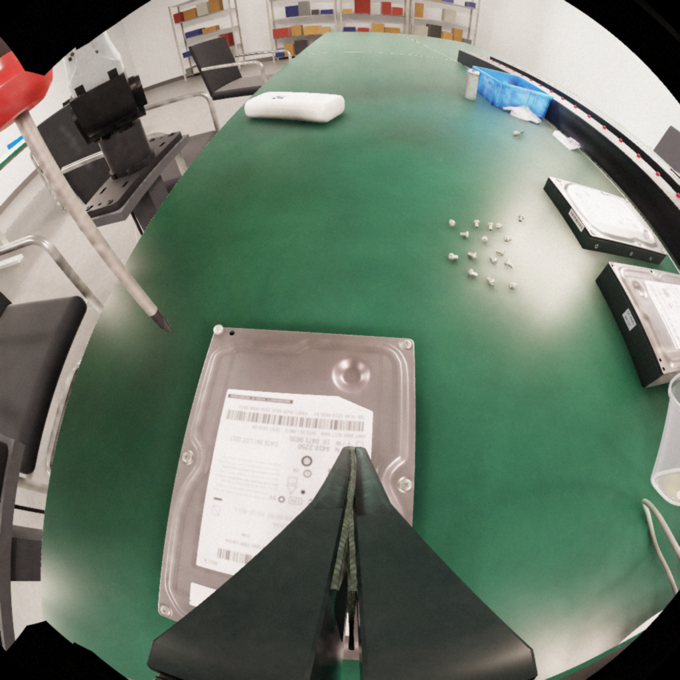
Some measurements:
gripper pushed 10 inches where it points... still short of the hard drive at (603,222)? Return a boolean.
False
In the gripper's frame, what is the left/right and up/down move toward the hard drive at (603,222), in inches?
Right 9.8 inches, then up 3.6 inches
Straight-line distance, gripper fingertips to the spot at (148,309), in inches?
Roughly 3.7 inches
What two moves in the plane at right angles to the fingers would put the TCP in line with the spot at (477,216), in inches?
Right 4.3 inches, then up 3.0 inches
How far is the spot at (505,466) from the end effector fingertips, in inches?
Roughly 3.7 inches
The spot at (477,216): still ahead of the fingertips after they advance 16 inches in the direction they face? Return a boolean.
False
